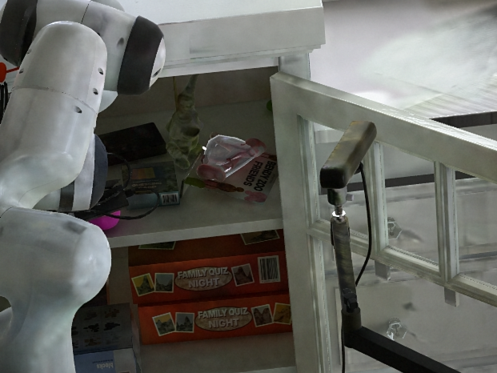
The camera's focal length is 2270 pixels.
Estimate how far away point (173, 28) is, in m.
3.323
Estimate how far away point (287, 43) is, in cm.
335.6
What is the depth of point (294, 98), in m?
3.373
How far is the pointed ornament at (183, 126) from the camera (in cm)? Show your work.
True span ~ 12.8 cm
Endpoints: (182, 90), (185, 168)
Apparent span = sqrt((185 - 182)**2 + (168 - 90)**2) = 78 px
Depth = focal length * true span / apparent span = 2270 * 12.8 / 78 = 372.5 cm
